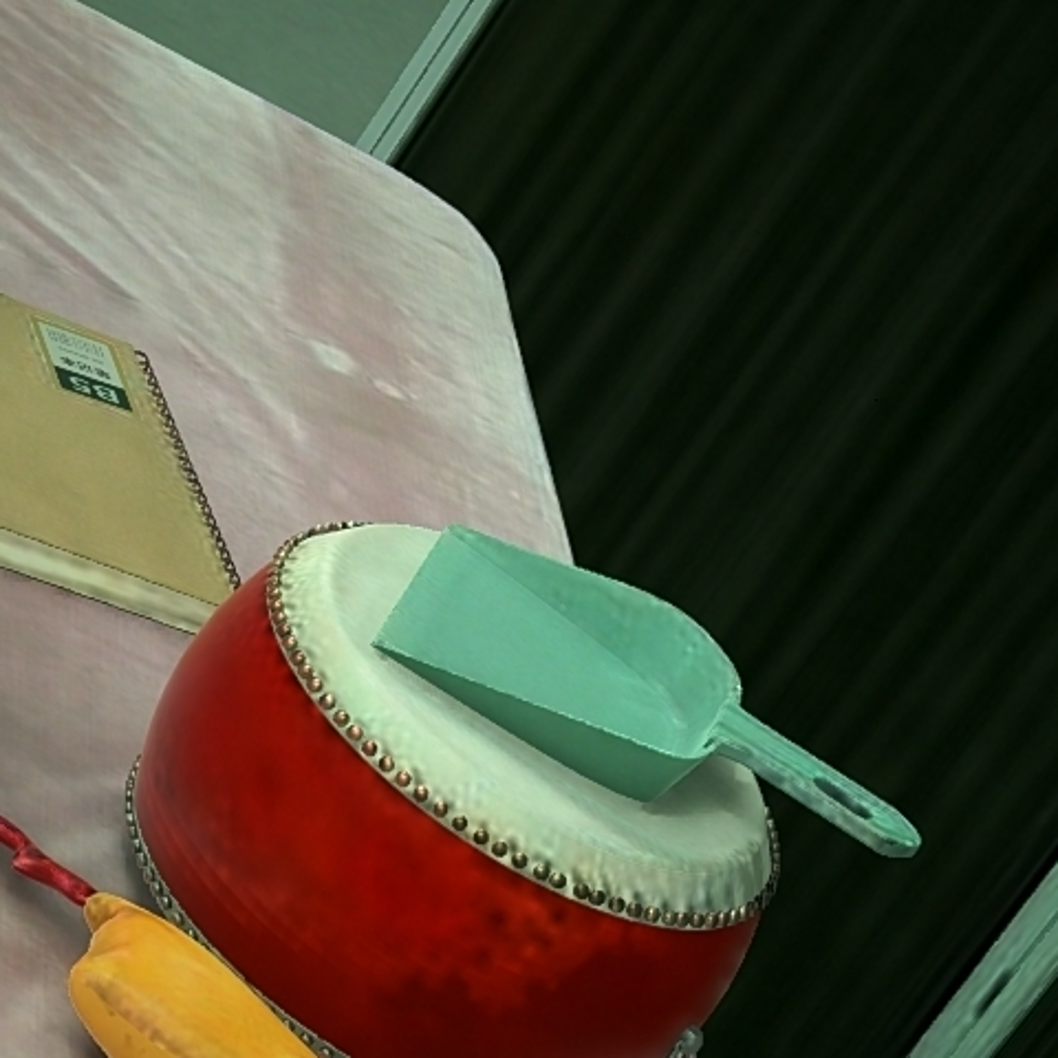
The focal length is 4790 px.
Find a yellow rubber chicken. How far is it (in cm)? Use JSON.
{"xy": [159, 970], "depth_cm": 158.6}
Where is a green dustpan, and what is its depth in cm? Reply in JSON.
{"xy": [569, 655], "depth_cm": 175.5}
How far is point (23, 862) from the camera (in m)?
1.647
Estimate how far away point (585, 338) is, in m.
2.715
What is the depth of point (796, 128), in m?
2.660
